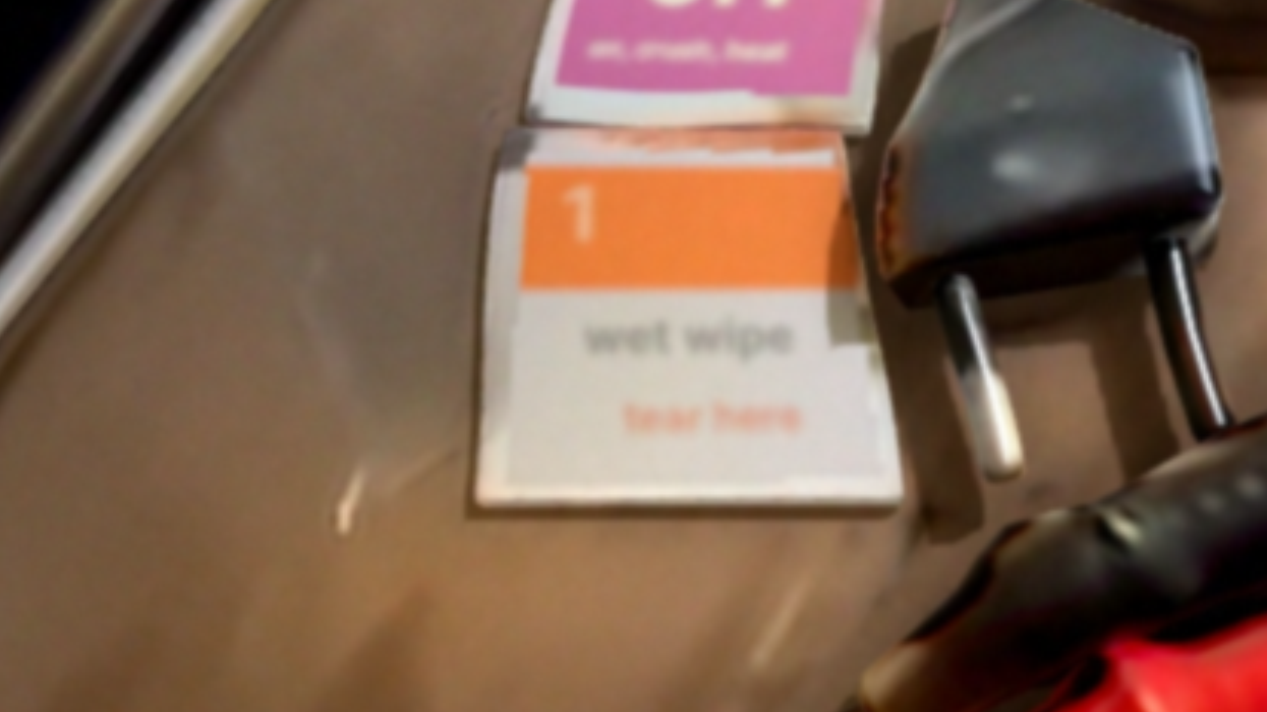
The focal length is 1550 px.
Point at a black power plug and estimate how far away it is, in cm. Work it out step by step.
Location: (1039, 154)
Edge pixels: (876, 218), (1223, 195)
Size in pixels = sqrt((1223 - 876)^2 + (218 - 195)^2) = 348 px
Physical size ≈ 2.9 cm
Depth = focal length * physical size / size in pixels = 1550 * 2.9 / 348 = 12.9 cm
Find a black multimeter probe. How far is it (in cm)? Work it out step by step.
Location: (1018, 603)
Edge pixels: (1169, 460), (1227, 604)
Size in pixels = sqrt((1227 - 1169)^2 + (604 - 460)^2) = 155 px
Physical size ≈ 1.2 cm
Depth = focal length * physical size / size in pixels = 1550 * 1.2 / 155 = 12.0 cm
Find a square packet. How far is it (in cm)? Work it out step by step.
Location: (682, 331)
Edge pixels: (483, 317), (873, 317)
Size in pixels = 873 - 483 = 390 px
Physical size ≈ 4.0 cm
Depth = focal length * physical size / size in pixels = 1550 * 4.0 / 390 = 15.9 cm
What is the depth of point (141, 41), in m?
0.182
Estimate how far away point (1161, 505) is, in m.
0.121
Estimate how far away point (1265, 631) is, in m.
0.115
